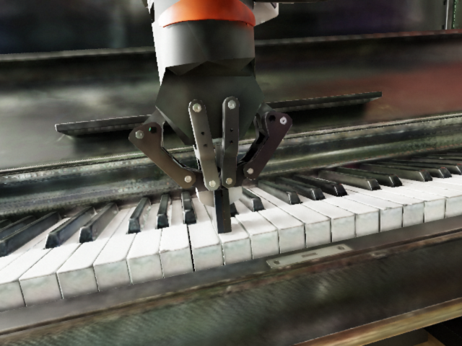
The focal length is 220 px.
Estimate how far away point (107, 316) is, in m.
0.142
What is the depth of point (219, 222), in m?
0.182
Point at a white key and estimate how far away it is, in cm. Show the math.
Pixel: (171, 236)
Edge pixels: (161, 240), (188, 236)
Apparent size = √((188 - 161)² + (240 - 236)²) = 27 px
True size ≈ 2.3 cm
Distance = focal length × true size / apparent size = 220 × 2.3 / 27 = 18.7 cm
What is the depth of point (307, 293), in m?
0.164
